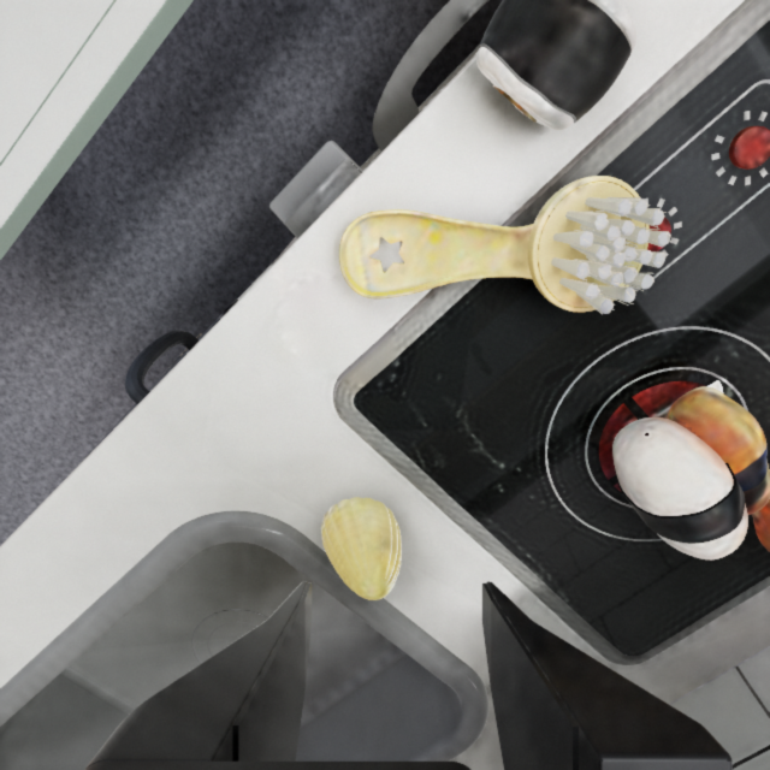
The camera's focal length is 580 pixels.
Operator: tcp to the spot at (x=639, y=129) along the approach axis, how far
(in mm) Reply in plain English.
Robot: Along where the gripper points, the separation between its tips and the spot at (x=639, y=129) is 8 mm.
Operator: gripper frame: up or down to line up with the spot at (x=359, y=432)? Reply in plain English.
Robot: For pointing at the spot at (x=359, y=432), the required vertical shift in the gripper's own frame is up.
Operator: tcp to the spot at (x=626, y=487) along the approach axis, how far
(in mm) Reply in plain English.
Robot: Along where the gripper points, the separation between its tips and the spot at (x=626, y=487) is 27 mm.
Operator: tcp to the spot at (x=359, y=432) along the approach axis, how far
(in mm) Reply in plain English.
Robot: Along where the gripper points, the separation between its tips and the spot at (x=359, y=432) is 47 mm.
